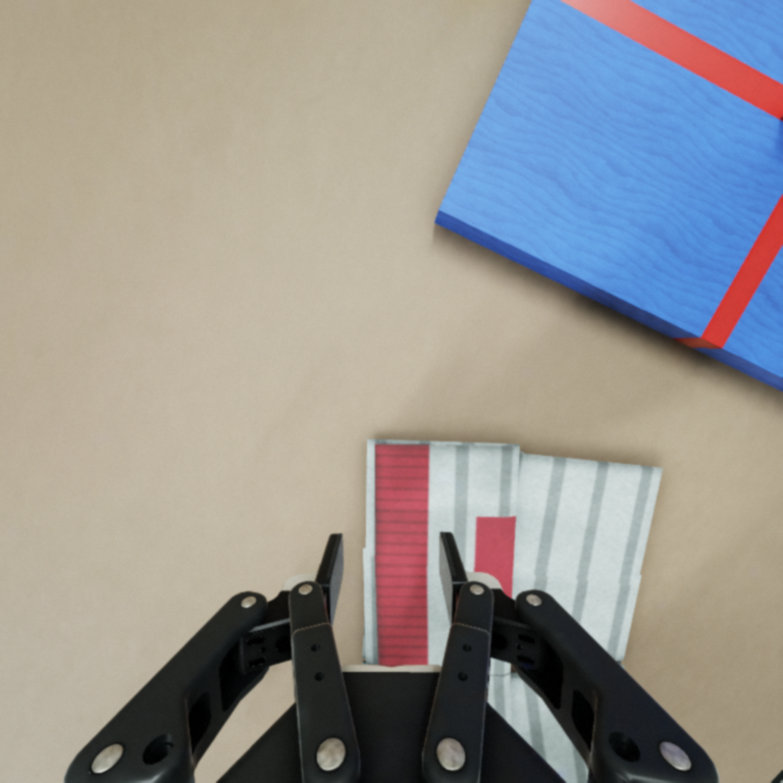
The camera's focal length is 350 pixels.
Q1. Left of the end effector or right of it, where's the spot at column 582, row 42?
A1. Right

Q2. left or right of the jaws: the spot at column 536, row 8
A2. Right

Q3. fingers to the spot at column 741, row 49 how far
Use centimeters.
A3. 29.9 cm

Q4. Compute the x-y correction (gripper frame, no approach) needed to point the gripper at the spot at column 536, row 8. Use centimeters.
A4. 7.0 cm right, 26.0 cm up

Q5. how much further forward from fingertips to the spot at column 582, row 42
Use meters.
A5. 0.033 m

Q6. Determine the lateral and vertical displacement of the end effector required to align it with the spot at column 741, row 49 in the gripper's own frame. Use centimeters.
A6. 17.1 cm right, 24.3 cm up

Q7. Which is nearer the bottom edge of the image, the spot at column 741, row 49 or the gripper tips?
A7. The gripper tips

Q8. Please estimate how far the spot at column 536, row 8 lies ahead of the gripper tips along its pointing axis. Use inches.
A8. 1.3 in

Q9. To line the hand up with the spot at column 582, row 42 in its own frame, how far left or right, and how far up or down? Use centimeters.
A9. 9.3 cm right, 24.6 cm up

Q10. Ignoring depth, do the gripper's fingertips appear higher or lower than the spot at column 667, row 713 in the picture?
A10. Higher

